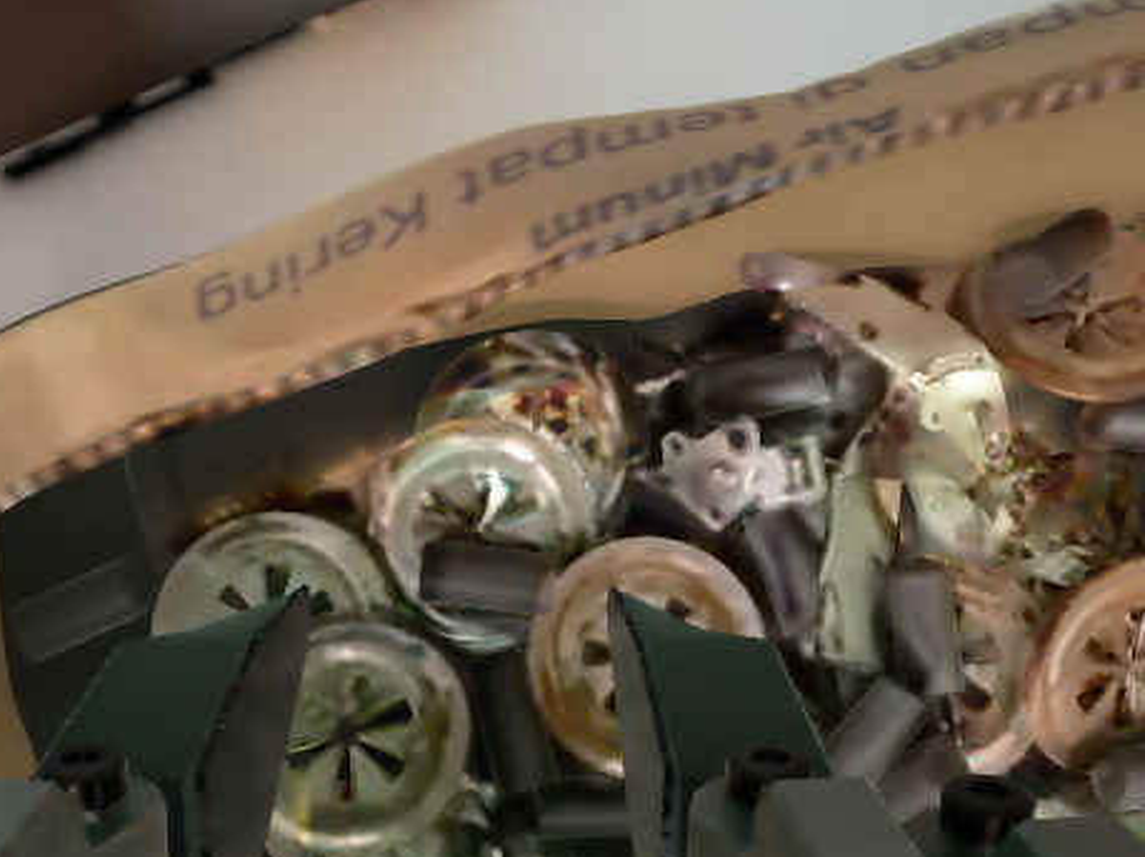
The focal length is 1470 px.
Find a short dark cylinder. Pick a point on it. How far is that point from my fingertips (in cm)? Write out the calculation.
Where the fingertips would meet: at (459, 609), depth ≈ 16.0 cm
Short dark cylinder: at (501, 585), depth ≈ 22.3 cm
Ahead = object depth - fingertip depth = 22.3 - 16.0 = 6.3 cm
Right of the fingertips ≈ 0.4 cm
Down from the fingertips ≈ 0.1 cm
Total distance = √(ahead² + right² + down²) = √(6.3² + 0.4² + 0.1²) = 6.3 cm
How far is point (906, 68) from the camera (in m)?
0.17
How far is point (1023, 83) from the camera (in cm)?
15.8
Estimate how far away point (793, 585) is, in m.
0.23
